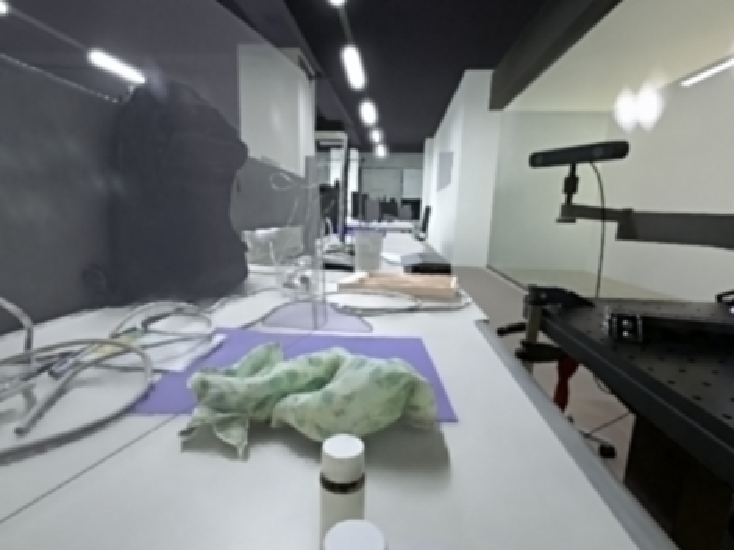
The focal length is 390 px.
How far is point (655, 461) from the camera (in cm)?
42.4
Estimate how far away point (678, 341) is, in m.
0.460
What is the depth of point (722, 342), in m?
0.445
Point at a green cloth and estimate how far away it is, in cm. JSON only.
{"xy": [286, 394], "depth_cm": 34.7}
